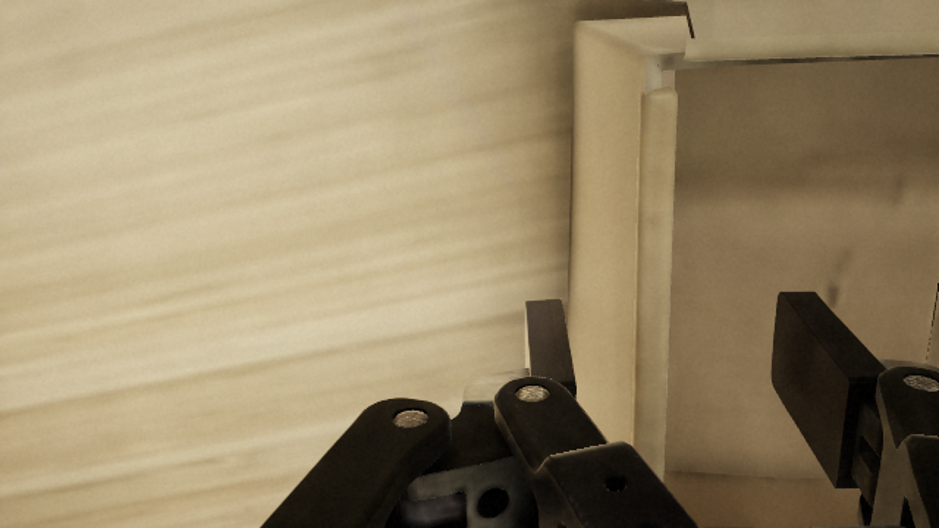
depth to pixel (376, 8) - 24.5 centimeters.
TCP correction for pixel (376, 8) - Left 7.2 centimeters and up 5.9 centimeters.
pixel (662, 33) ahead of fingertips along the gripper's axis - 4.1 centimeters.
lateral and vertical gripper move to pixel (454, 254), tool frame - Left 4.9 centimeters and down 2.0 centimeters.
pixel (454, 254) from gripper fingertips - 11.4 centimeters.
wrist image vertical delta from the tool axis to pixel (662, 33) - Up 5.7 centimeters.
